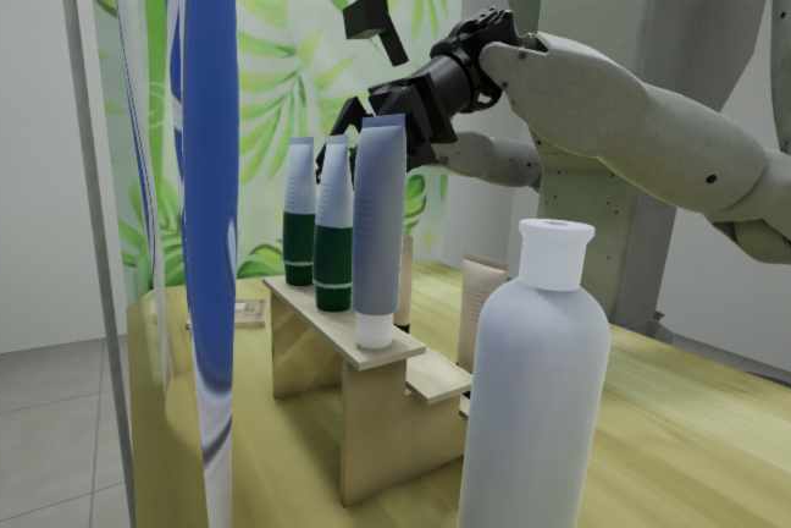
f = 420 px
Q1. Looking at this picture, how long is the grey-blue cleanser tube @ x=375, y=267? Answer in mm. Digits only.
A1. 114

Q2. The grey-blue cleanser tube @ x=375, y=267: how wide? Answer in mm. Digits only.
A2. 30

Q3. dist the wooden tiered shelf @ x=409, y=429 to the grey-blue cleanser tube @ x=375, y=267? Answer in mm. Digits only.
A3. 135

